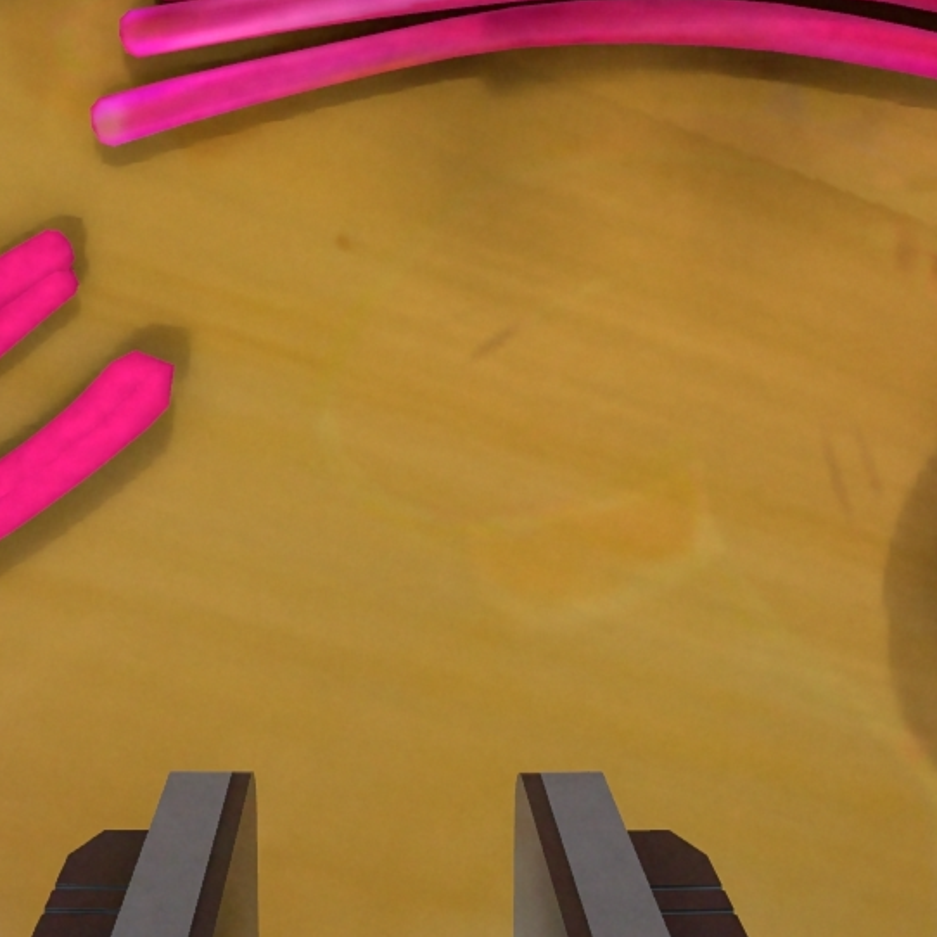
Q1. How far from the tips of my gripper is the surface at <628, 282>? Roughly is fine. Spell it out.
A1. Thirteen centimetres.

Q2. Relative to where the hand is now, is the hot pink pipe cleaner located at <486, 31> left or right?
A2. Right.

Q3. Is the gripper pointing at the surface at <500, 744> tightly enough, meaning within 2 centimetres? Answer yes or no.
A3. No.

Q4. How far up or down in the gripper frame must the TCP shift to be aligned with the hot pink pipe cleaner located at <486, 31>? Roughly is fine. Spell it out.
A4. Seven centimetres up.

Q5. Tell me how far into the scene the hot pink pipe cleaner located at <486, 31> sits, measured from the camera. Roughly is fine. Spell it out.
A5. Twenty-four centimetres.

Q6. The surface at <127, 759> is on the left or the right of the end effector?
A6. Left.

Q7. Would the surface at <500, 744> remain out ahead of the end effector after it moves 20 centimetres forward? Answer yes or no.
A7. No.

